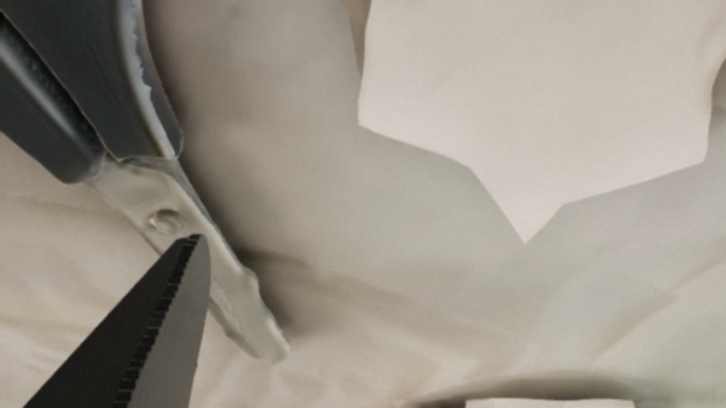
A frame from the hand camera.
Prompt: Along the approach direction, how far must the gripper still advance to reach the point at (385, 56) (millimetres)? Number only.
Response: 29

Prompt: Project the fingertip-to-point at (617, 25) vector onto the approach axis: how long is it (millimetres)? Number only.
Response: 27

Prompt: Does reaching the point at (385, 56) mean moving the hand left or right?
Response: left

Prompt: Is the point at (617, 25) located on the left relative to the gripper in this image? Write 1 for yes and 0 for no.
Response: 0

